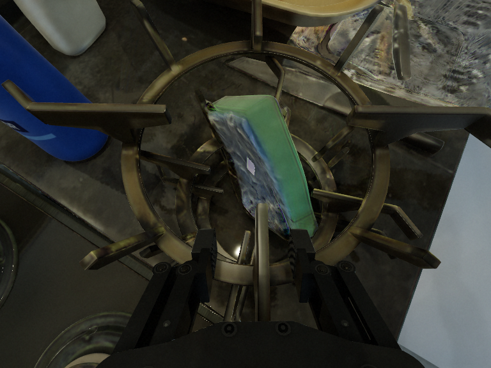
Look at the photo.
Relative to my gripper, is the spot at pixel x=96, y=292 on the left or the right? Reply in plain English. Relative to the end effector, the spot at pixel x=96, y=292 falls on the left.
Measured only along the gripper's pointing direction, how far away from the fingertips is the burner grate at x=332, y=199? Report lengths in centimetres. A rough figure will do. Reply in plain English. The remaining forward travel before the fingers are even with the burner grate at x=332, y=199 is 5 cm.
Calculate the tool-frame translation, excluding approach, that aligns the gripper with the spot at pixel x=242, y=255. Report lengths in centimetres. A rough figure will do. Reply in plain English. The alignment correction needed for the spot at pixel x=242, y=255 in the gripper's frame is 1 cm to the left and 3 cm down.
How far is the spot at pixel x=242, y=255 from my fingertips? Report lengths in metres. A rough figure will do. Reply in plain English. Straight-line range from the fingertips to the spot at pixel x=242, y=255: 0.03 m.
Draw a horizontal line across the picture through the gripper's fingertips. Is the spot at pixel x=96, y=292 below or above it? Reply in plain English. In the picture, the spot at pixel x=96, y=292 is below the gripper's fingertips.
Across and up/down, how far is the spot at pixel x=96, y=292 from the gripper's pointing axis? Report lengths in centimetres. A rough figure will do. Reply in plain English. The alignment correction needed for the spot at pixel x=96, y=292 in the tool frame is 16 cm to the left and 15 cm down.
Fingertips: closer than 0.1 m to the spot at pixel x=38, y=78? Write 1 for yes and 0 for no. 0
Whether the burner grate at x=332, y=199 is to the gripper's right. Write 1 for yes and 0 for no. 1
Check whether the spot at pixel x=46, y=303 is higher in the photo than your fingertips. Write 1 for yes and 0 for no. 0.
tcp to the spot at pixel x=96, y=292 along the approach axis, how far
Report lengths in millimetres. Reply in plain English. The spot at pixel x=96, y=292 lies ahead of the gripper tips, along the gripper axis, by 83 mm.
